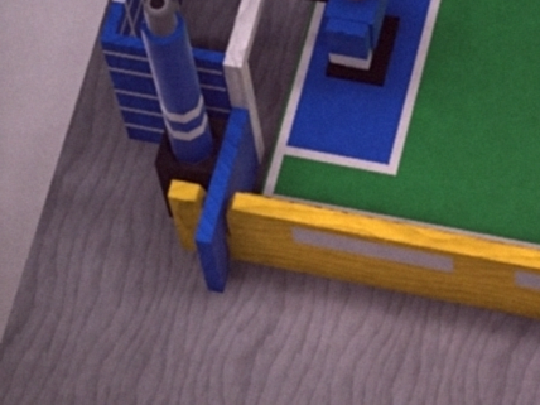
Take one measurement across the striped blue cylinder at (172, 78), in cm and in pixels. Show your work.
Actual size ≈ 1.3 cm
Opposite edges: (155, 83), (196, 73)
Apparent size = √((196 − 155)² + (83 − 73)²) = 42 px
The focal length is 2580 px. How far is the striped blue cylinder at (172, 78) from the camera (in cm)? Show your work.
Depth = focal length × actual size ÷ apparent size = 2580 × 1.3 ÷ 42 = 79.9 cm
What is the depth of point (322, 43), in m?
0.87
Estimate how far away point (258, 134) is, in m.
0.85
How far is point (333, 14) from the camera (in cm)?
82.8
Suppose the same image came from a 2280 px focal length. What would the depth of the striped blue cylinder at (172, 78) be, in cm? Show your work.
Depth = focal length × actual size ÷ apparent size = 2280 × 1.3 ÷ 42 = 70.6 cm
